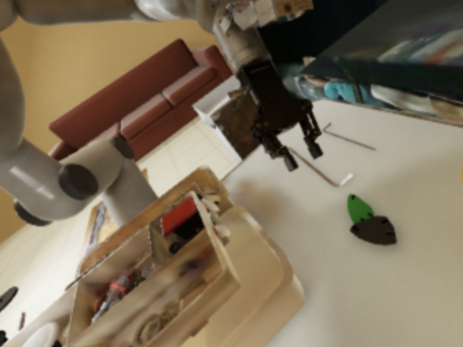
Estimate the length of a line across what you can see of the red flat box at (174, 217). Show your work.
Actual size: about 4.7 cm
Edges: (162, 228), (193, 203)
Size in pixels = sqrt((193 - 162)^2 + (228 - 203)^2) = 40 px
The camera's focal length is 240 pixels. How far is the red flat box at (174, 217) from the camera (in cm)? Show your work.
Depth = focal length * actual size / size in pixels = 240 * 4.7 / 40 = 28.2 cm
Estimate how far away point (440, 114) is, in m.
0.513
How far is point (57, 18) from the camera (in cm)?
49.7
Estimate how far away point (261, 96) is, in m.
0.319
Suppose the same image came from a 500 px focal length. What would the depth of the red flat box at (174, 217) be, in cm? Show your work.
Depth = focal length * actual size / size in pixels = 500 * 4.7 / 40 = 58.8 cm
